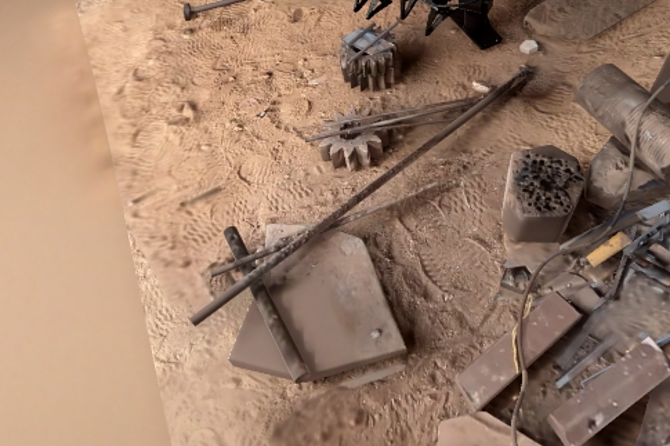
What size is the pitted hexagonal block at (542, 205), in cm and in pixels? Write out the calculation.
Actual size ~ 22.5 cm
Endpoints: (537, 242), (551, 145)
Size in the image = sqrt((551 - 537)**2 + (242 - 145)**2) = 98 px
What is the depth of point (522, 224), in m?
1.176
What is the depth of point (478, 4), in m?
1.583
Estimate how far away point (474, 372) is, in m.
1.062
